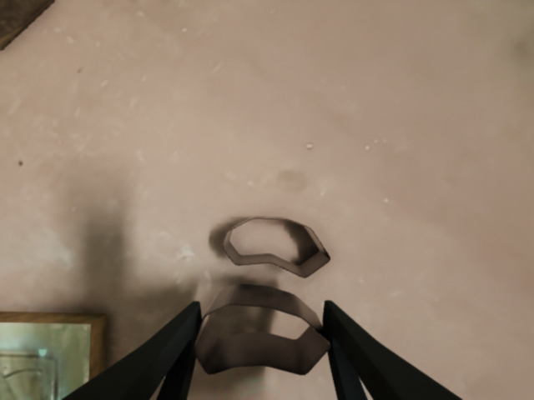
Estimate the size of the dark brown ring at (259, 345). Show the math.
Real size ≈ 5.5 cm
Opposite edges: (198, 329), (324, 329)
Size in pixels = 324 - 198 = 126 px
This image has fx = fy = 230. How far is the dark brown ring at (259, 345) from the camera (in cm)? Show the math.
Depth = focal length × real size / size in pixels = 230 × 5.5 / 126 = 10.0 cm
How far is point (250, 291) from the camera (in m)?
0.107
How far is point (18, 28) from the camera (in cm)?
14.4
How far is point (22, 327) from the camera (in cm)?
12.9
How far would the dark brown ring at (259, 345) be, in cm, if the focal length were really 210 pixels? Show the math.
Depth = focal length × real size / size in pixels = 210 × 5.5 / 126 = 9.2 cm
